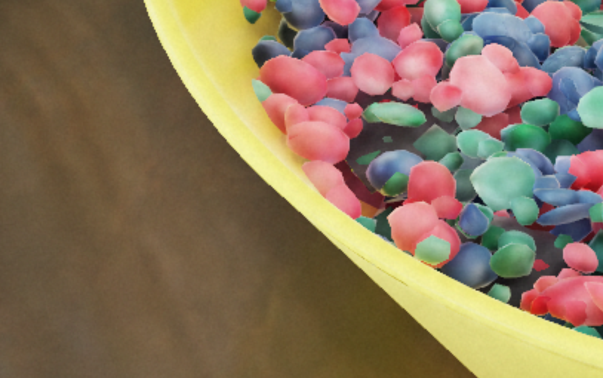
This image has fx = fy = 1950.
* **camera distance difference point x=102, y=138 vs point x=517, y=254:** 8.6 cm
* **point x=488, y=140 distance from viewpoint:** 23.1 cm
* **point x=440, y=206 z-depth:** 22.0 cm
